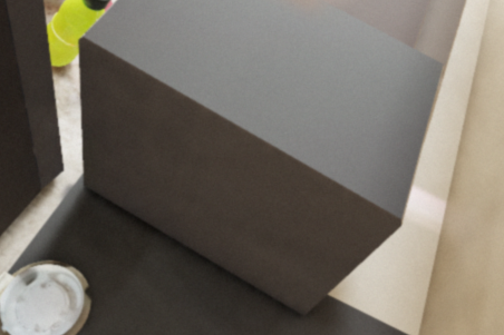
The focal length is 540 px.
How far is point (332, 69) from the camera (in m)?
0.54
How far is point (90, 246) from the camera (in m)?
0.67
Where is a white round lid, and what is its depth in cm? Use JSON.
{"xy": [45, 294], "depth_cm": 62.0}
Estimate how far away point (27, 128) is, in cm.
56.2
